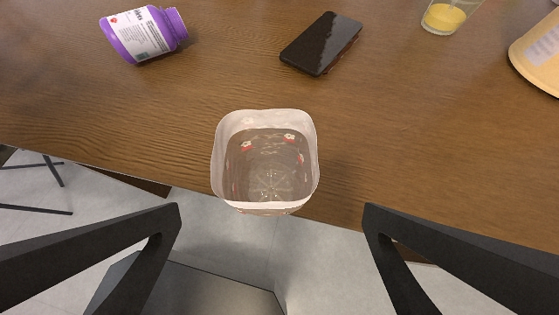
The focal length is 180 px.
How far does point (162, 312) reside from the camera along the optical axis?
0.54 m

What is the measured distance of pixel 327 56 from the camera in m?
0.27

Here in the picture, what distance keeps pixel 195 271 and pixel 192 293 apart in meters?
0.06

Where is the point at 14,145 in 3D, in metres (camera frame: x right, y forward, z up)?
(-0.326, 0.222, 0.015)

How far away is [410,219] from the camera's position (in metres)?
0.06

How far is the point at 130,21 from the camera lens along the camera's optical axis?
24.0cm

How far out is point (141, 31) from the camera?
0.807 feet

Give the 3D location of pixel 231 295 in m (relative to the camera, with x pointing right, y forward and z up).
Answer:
(-0.148, 0.561, -0.429)

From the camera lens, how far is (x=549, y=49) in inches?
9.59

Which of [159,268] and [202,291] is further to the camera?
[202,291]

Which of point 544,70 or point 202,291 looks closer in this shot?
point 544,70

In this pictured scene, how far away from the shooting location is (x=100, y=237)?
0.05 m

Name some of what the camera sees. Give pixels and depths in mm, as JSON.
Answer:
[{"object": "clear plastic cup", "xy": [276, 143], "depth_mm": 166}, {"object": "dark phone", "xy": [315, 45], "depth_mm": 282}]

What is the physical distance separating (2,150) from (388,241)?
1.10m

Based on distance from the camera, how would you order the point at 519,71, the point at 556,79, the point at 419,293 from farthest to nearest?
the point at 519,71 > the point at 556,79 > the point at 419,293

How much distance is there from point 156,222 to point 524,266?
0.338ft

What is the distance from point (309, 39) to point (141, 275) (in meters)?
0.34

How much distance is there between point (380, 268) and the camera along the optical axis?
2.97 inches
